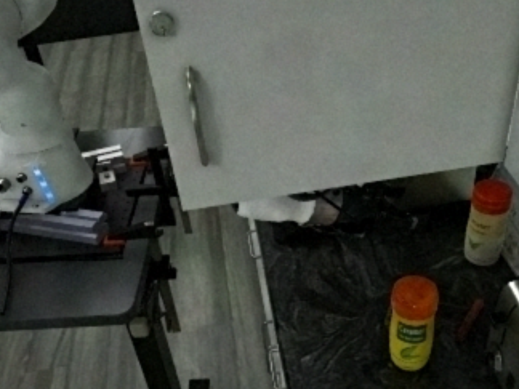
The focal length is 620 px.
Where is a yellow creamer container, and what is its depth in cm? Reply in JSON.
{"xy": [417, 336], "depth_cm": 101.5}
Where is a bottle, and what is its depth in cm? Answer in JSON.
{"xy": [482, 248], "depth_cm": 122.8}
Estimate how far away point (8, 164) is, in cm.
109.2
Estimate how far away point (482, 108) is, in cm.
70.4
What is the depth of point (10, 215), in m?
1.130
